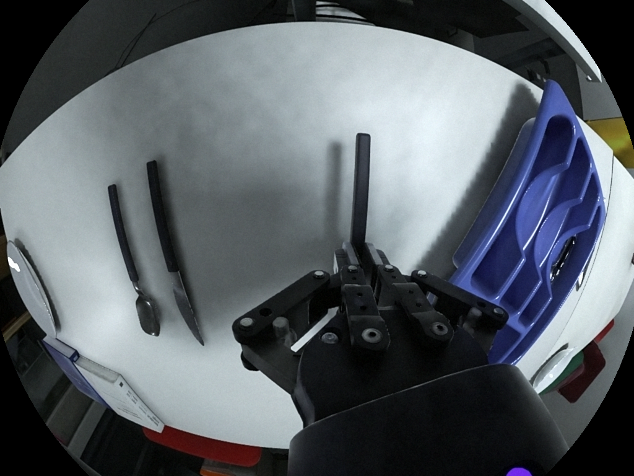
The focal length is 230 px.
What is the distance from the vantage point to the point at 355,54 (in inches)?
5.63

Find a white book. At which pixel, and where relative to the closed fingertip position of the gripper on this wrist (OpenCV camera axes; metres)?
(131, 403), offset (-0.450, 0.363, 0.122)

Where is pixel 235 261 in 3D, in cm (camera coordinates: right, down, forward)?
(-7.7, 2.2, 20.3)

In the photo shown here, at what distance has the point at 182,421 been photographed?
348 millimetres

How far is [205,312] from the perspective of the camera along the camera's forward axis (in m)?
0.224

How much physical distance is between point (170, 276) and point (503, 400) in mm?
260

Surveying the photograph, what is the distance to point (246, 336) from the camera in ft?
0.243

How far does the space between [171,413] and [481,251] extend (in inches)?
25.41

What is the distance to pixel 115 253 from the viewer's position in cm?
19.8

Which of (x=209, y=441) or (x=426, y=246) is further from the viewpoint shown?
(x=209, y=441)

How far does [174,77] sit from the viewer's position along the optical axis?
14.1 centimetres

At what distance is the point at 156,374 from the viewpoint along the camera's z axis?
0.278m

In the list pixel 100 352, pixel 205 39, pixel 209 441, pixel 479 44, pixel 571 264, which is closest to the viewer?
pixel 205 39

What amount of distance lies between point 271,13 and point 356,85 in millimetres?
994

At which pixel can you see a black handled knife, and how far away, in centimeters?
(152, 174), 16.3 centimeters

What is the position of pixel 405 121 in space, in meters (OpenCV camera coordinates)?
(0.075, -0.098, 0.164)

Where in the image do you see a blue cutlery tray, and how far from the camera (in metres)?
(522, 251), 0.164 metres

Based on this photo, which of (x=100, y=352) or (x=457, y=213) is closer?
(x=457, y=213)

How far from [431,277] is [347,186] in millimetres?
103

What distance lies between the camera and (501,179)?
170mm

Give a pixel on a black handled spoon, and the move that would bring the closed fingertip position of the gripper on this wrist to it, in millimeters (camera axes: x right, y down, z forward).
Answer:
(153, 321), offset (-237, 94, 53)
